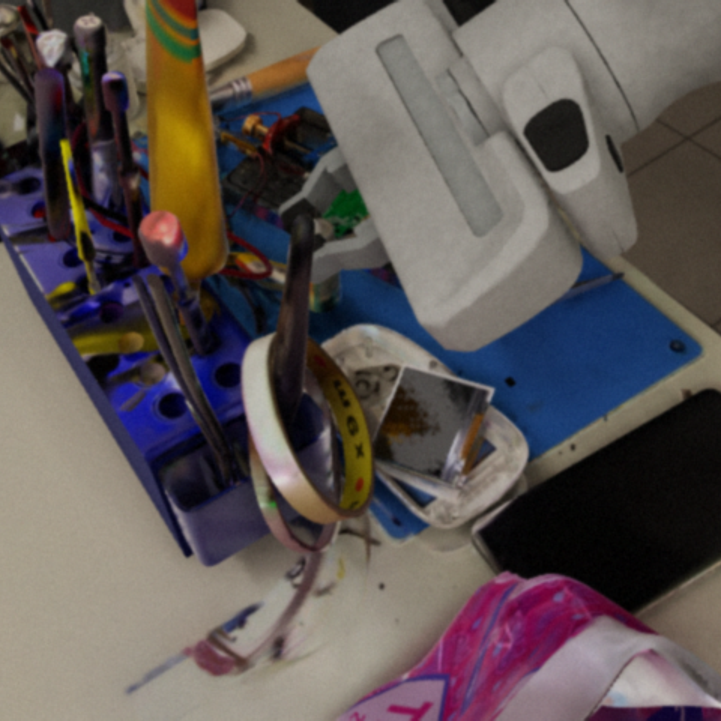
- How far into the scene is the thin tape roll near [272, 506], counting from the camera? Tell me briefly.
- I'd say 391 millimeters.
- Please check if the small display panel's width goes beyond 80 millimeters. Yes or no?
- No
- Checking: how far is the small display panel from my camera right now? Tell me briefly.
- About 476 millimeters.
